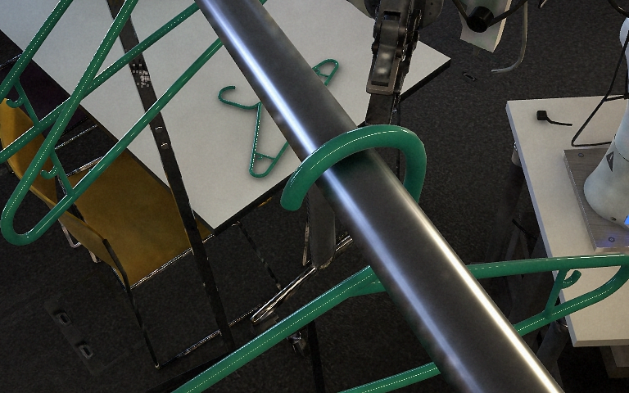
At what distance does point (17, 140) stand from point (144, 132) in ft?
3.14

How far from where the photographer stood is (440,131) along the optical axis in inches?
97.26

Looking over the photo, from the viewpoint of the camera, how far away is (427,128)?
8.144 feet

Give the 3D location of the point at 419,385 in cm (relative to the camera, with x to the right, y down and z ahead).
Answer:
(30.0, 53.8, 183.1)

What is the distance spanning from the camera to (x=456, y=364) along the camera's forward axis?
0.18 meters

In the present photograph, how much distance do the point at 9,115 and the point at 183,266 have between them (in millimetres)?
775

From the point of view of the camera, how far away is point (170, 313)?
6.619 feet

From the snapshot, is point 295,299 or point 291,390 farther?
point 295,299

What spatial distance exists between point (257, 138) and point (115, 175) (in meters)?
0.59

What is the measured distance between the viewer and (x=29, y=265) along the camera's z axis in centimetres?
216.2

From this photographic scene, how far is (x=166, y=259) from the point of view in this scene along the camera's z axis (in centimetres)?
164.5

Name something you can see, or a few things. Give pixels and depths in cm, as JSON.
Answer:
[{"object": "dark metal bar", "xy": [486, 362], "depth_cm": 17.6}, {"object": "green hanger", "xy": [242, 106], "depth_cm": 151.3}]

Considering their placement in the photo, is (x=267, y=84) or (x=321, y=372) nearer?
(x=267, y=84)

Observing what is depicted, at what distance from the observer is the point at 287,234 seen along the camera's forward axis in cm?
219.2

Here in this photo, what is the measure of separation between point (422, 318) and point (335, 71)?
1431mm

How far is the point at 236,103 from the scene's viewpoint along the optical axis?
1.52 m

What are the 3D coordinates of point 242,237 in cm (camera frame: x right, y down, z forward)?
(-24.7, 13.8, 219.5)

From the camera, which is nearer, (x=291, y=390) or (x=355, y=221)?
(x=355, y=221)
